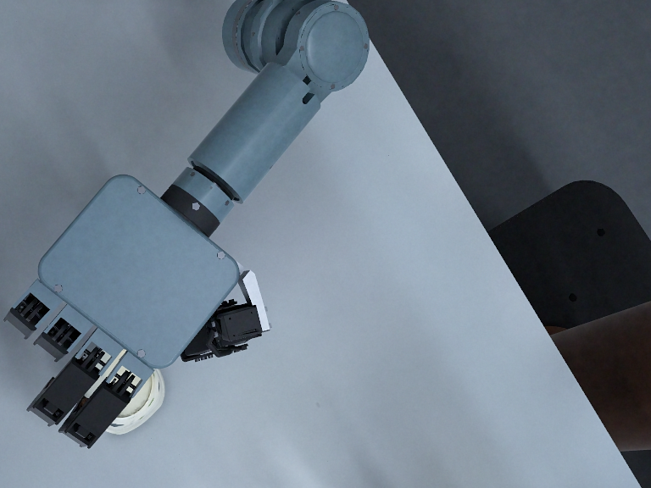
Estimate depth: the spot at x=283, y=89. Give it in inches. Digits only.
27.5
Estimate depth: the spot at x=257, y=472. Give it in inches. Digits only.
34.4
Estimate depth: the spot at x=566, y=296. Give it in inches. Digits only.
57.2
Estimate depth: the spot at x=576, y=289. Give it in inches. Digits only.
57.4
Estimate depth: the spot at x=14, y=429. Give it in inches. Digits only.
33.3
Estimate depth: the spot at x=27, y=434. Give it in inches. Digits only.
33.3
If I'm looking through this camera, how far away is the spot at x=297, y=435 (inches)? Digits only.
34.9
